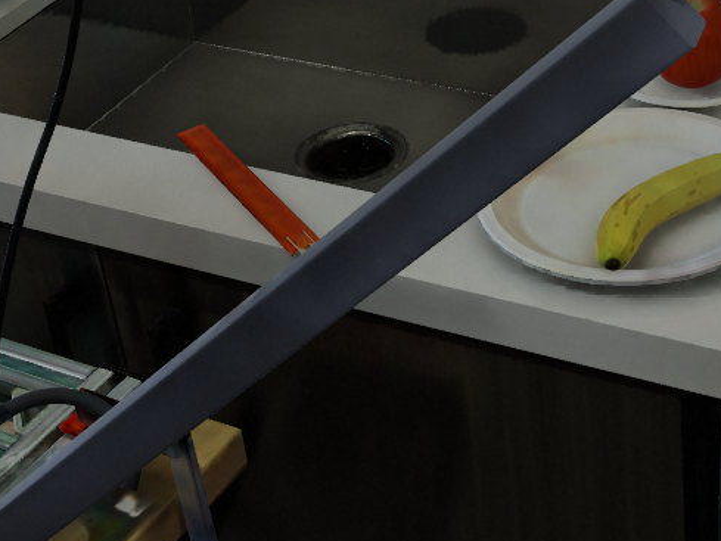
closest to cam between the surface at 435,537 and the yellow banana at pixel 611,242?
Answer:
the yellow banana at pixel 611,242
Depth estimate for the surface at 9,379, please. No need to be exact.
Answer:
1.2 m
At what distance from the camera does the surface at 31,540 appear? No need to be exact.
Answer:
0.9 m
